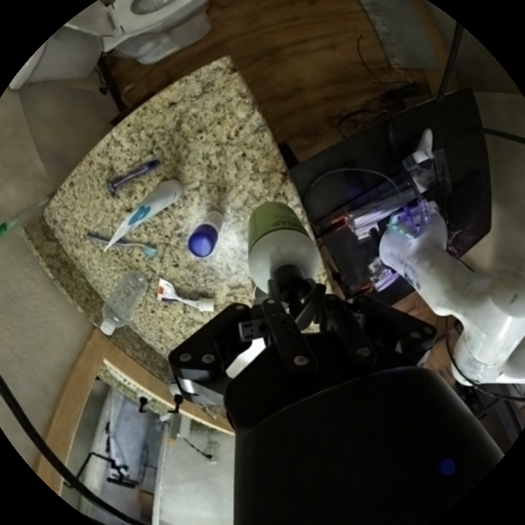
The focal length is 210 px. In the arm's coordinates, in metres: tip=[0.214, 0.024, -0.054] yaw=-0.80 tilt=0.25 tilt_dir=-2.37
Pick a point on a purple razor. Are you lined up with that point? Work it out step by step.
Purple razor: pixel (146, 167)
Spot straight below the gripper: (288, 281)
Error right in the image ≈ -0.209 m
Error up in the image ≈ 0.090 m
Image right, in the arm's axes = (cos(yaw), sin(yaw)) = (cos(-0.80), sin(-0.80)) = (0.697, -0.717)
Image up, in the arm's axes = (-sin(yaw), cos(yaw)) = (0.717, 0.697)
Move = error right * image right + error up * image up = -0.209 * (0.697, -0.717) + 0.090 * (0.717, 0.697) = (-0.081, 0.213) m
Goal = tip + move = (0.214, 0.024) + (-0.081, 0.213) = (0.133, 0.237) m
Length of the move = sqrt((-0.081)^2 + 0.213^2) = 0.228 m
Lined up (within 0.02 m)? 0.228 >= 0.02, so no
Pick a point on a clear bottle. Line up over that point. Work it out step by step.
Clear bottle: pixel (119, 314)
Spot straight below the gripper: (288, 281)
Error right in the image ≈ -0.277 m
Error up in the image ≈ -0.137 m
Image right, in the arm's axes = (cos(yaw), sin(yaw)) = (cos(-0.80), sin(-0.80)) = (0.697, -0.717)
Image up, in the arm's axes = (-sin(yaw), cos(yaw)) = (0.717, 0.697)
Move = error right * image right + error up * image up = -0.277 * (0.697, -0.717) + (-0.137) * (0.717, 0.697) = (-0.291, 0.103) m
Goal = tip + move = (0.214, 0.024) + (-0.291, 0.103) = (-0.077, 0.127) m
Length of the move = sqrt((-0.291)^2 + 0.103^2) = 0.309 m
Lined up before the move (within 0.02 m)? 0.309 >= 0.02, so no
